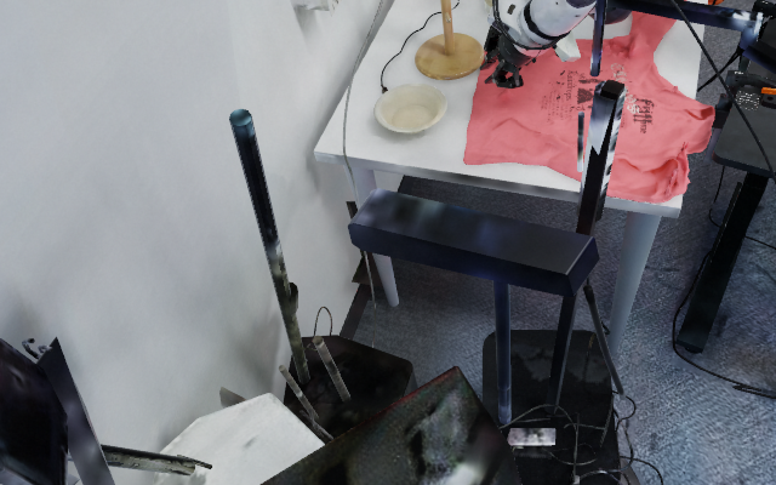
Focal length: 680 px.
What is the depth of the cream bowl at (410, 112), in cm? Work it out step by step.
True size: about 16.0 cm
Opposite edges: (374, 107), (447, 107)
Size in pixels = 447 - 374 = 73 px
Distance = focal length * true size / size in pixels = 680 * 16.0 / 73 = 149.0 cm
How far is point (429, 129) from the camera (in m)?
1.493
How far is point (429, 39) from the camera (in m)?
1.660
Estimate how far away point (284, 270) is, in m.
1.044
